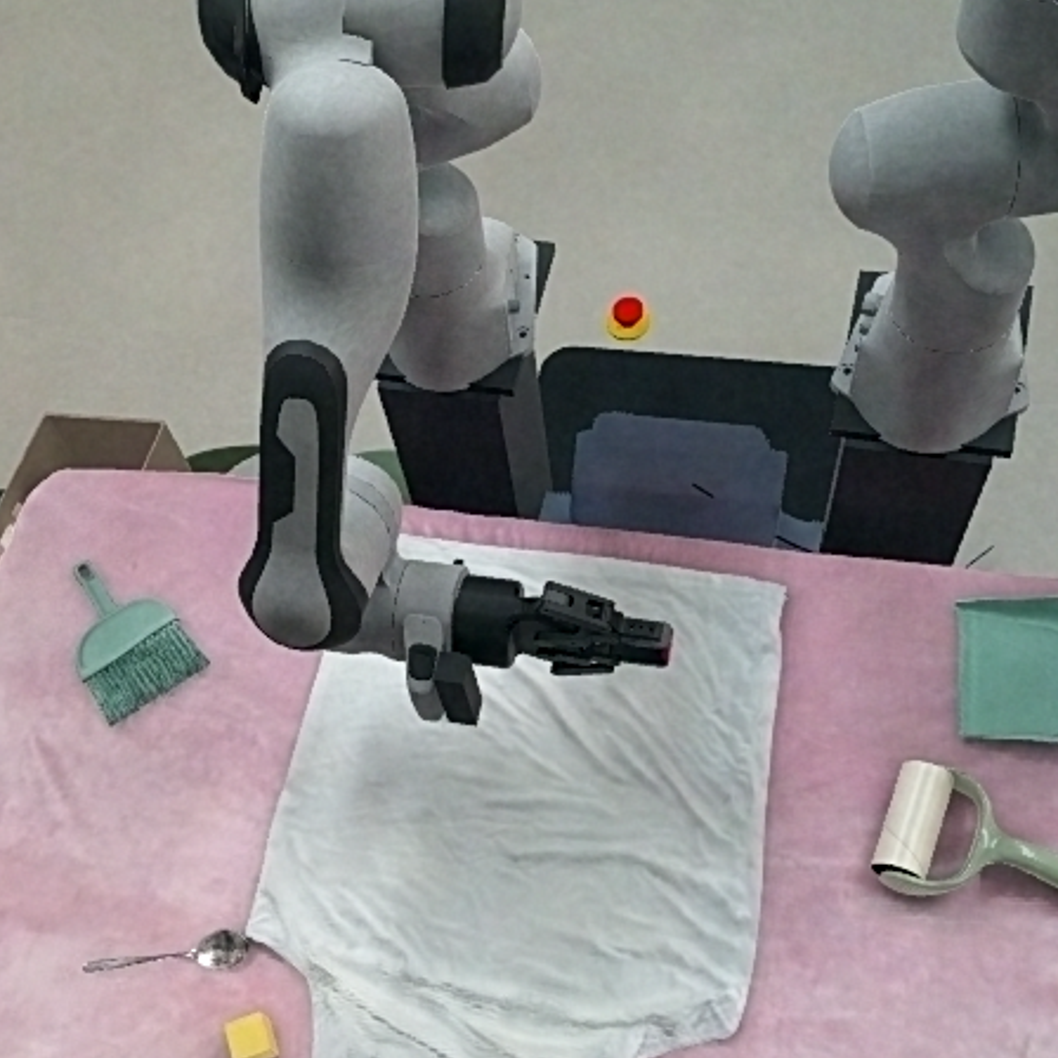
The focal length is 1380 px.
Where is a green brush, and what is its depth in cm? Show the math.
Pixel: (112, 671)
Edge pixels: (75, 656), (165, 602)
Apparent size = sqrt((165 - 75)^2 + (656 - 602)^2) = 105 px
Real size: about 11.0 cm
Depth = focal length * real size / apparent size = 1380 * 11.0 / 105 = 144.6 cm
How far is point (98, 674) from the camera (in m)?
1.44
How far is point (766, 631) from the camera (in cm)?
131.5
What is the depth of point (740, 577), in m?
1.35
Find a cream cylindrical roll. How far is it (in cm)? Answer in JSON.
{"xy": [915, 787], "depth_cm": 119.6}
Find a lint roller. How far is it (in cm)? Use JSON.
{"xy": [983, 848], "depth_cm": 116.4}
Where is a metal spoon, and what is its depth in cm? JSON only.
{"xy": [227, 945], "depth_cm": 129.9}
